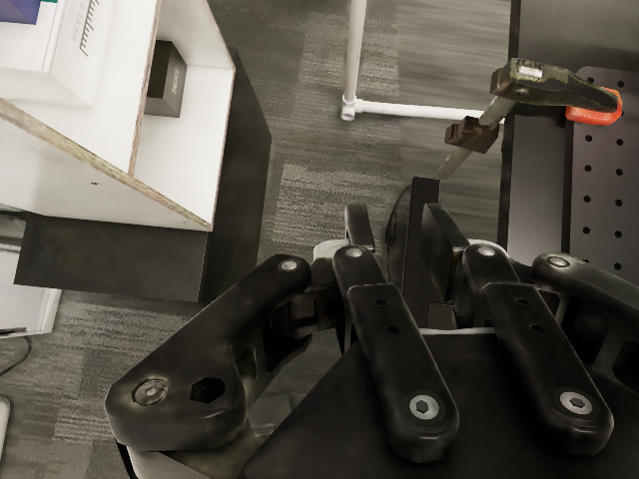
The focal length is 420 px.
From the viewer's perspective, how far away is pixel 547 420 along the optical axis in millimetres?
64

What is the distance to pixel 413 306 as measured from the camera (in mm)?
1078

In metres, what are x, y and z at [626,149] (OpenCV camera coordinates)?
(0.248, -0.073, 0.322)

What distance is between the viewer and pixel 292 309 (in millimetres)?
112

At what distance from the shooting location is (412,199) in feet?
3.679

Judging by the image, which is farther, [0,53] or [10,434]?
[10,434]

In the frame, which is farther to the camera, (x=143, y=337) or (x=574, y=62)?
(x=143, y=337)

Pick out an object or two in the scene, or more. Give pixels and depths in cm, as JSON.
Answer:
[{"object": "white shelf cabinet", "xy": [109, 168], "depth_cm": 40.7}, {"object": "small dark grey box", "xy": [162, 108], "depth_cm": 72.9}]

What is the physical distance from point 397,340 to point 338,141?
1.236 metres

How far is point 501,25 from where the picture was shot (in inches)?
51.61

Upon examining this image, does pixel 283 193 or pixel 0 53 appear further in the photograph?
pixel 283 193

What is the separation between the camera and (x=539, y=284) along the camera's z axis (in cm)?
11.2

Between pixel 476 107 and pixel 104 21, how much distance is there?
110.8cm

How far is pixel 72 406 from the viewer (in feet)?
3.898

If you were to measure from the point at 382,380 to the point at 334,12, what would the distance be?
1.468 meters

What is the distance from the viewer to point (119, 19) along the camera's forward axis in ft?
1.524

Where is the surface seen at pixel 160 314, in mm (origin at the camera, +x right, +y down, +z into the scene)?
(-451, 215, 1215)

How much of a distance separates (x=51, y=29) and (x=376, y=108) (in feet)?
3.208
